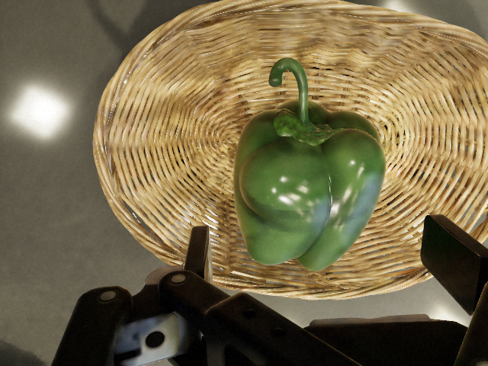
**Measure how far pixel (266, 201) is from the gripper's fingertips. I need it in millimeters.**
24 millimeters.

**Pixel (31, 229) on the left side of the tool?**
Yes.

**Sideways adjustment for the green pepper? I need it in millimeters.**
6 millimeters to the left.

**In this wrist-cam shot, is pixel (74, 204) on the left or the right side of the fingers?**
Left.

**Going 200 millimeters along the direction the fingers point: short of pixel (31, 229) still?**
No.

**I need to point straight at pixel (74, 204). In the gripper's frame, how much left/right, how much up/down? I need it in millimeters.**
140 millimeters to the left and 26 millimeters down.

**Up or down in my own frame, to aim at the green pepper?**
Up.

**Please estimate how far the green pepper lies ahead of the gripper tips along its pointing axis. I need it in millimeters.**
12 millimeters.

